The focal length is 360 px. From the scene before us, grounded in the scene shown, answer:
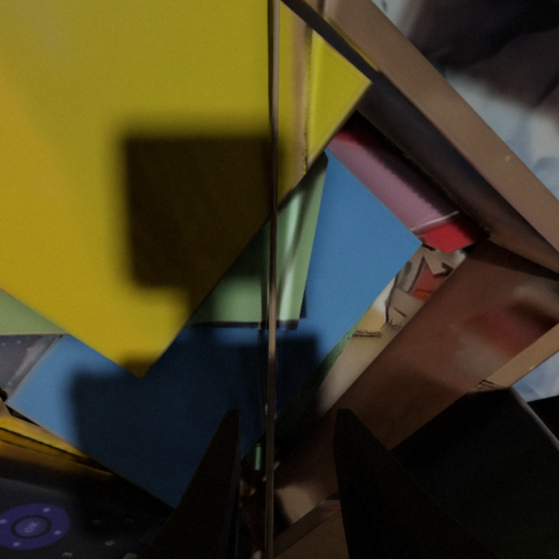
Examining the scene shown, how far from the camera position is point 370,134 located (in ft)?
0.465

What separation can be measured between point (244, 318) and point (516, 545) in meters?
0.097

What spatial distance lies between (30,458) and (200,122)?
0.442ft

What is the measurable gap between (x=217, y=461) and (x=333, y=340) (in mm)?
92

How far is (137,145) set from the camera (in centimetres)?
9.6

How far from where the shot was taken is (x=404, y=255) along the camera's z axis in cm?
15.3

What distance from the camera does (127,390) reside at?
13.6 centimetres

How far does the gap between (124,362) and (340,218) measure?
0.096 m

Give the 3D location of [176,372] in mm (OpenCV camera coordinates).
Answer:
(-41, 37, 139)

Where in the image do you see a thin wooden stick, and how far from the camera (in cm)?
[270, 363], 12.4 cm

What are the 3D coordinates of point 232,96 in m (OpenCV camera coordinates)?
(-0.013, -0.048, 0.094)

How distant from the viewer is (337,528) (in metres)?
1.576

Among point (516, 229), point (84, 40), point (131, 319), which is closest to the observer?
point (84, 40)

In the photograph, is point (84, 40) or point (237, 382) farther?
point (237, 382)

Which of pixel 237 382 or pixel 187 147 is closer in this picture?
pixel 187 147

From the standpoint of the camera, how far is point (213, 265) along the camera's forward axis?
0.352ft

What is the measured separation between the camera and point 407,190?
0.500 feet

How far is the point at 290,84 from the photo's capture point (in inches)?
3.69
